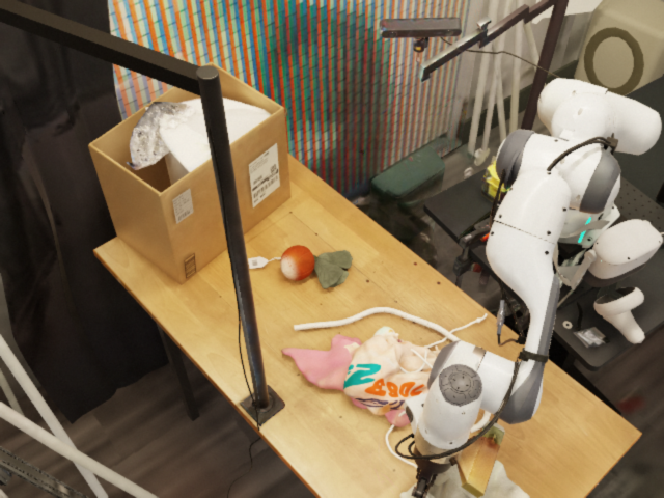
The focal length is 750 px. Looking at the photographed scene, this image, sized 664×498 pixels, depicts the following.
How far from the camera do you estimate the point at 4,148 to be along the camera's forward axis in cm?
170.6

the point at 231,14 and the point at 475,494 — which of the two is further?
the point at 231,14

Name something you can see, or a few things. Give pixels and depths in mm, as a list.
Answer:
- controller (620, 314): 1633 mm
- vegetable plushie (293, 260): 1780 mm
- thick white rope (307, 326): 1721 mm
- peach cloth (383, 385): 1570 mm
- small plastic bag (588, 337): 1685 mm
- pink cloth (337, 358): 1631 mm

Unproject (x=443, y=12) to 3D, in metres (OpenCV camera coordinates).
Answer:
(0.404, -0.855, 2.699)

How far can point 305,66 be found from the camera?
2398mm

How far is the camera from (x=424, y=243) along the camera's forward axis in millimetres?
2919

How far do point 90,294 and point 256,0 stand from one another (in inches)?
38.53

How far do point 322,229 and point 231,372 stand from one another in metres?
0.47

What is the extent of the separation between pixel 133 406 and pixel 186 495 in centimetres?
38.4

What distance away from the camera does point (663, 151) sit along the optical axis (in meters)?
2.10

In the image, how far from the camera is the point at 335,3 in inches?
91.11

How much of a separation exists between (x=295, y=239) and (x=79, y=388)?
1.01 m

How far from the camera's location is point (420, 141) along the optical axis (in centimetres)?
312.1

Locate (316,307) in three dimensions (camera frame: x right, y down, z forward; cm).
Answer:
(-3.6, 14.0, 177.4)

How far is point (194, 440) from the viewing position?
2489 millimetres

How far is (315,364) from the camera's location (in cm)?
164.4

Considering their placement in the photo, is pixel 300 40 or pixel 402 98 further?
pixel 402 98

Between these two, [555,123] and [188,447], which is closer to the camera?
[555,123]
